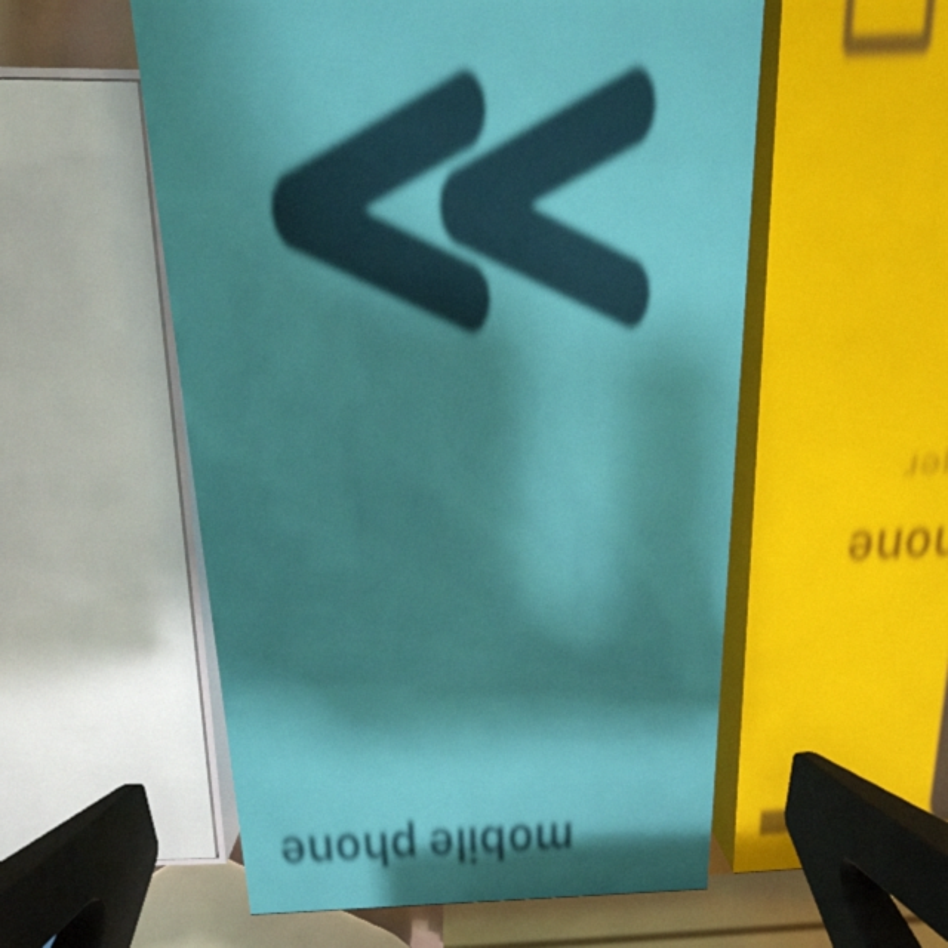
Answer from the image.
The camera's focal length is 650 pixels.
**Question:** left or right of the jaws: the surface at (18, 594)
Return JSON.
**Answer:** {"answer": "left"}

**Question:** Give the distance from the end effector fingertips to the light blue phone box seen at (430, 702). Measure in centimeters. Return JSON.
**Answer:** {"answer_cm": 2.0}

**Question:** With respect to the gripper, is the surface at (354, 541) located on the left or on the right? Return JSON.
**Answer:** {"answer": "left"}

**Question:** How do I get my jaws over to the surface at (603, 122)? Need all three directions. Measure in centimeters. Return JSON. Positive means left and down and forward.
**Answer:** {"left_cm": -2.0, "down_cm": -9.9, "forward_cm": 2.8}

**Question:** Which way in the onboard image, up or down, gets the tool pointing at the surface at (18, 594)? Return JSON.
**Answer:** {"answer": "up"}

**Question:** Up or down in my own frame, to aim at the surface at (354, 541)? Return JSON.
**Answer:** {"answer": "up"}

